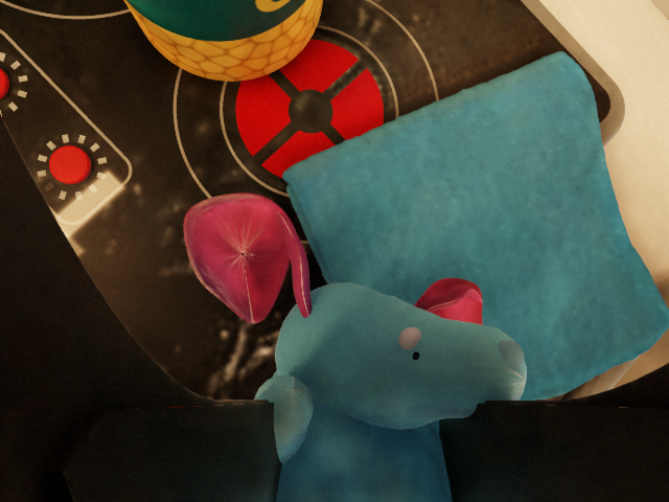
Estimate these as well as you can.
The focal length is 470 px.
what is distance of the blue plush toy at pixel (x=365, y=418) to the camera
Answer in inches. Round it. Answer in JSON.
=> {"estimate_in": 4}
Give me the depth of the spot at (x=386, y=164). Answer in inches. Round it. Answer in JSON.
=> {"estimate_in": 6}
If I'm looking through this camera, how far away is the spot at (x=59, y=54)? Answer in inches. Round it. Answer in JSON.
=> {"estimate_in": 6}
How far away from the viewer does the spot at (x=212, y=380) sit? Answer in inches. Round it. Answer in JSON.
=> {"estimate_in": 6}
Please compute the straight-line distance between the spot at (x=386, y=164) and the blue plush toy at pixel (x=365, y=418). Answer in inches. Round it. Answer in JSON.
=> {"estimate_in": 3}
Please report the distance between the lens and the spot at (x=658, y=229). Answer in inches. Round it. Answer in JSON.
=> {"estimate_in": 7}
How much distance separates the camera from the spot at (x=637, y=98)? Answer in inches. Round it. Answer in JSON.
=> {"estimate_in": 7}
